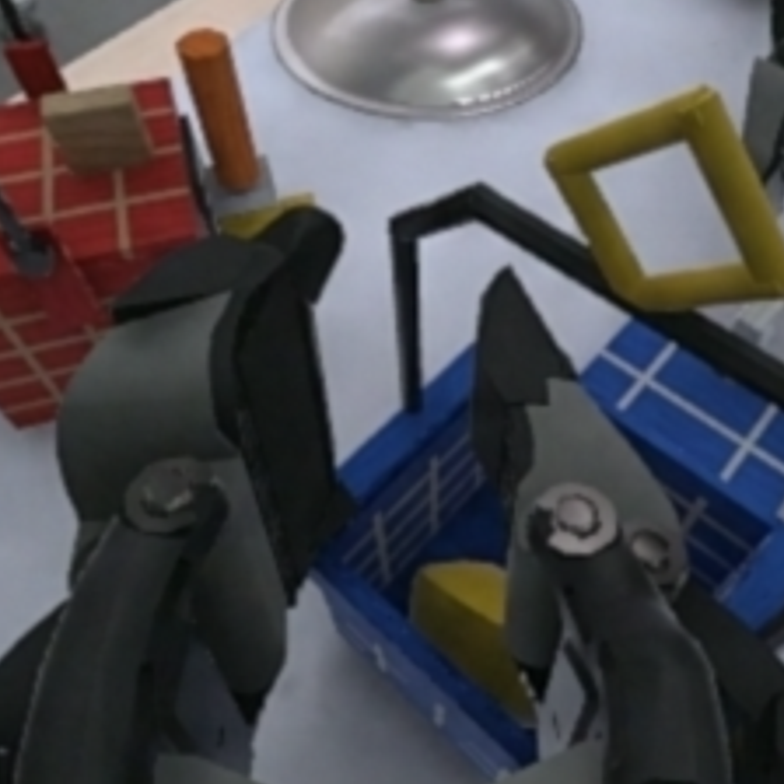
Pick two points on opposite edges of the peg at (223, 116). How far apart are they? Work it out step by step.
True size ≈ 4.5 cm
Edges: (197, 28), (245, 188)
Apparent size = sqrt((245 - 197)^2 + (188 - 28)^2) = 167 px
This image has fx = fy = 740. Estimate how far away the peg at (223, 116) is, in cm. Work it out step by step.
Depth = focal length * true size / apparent size = 740 * 4.5 / 167 = 19.9 cm
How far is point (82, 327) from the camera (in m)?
0.202
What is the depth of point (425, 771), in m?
0.176
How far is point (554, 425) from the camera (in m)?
0.101
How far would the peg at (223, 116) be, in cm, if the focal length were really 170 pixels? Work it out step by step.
Depth = focal length * true size / apparent size = 170 * 4.5 / 167 = 4.6 cm
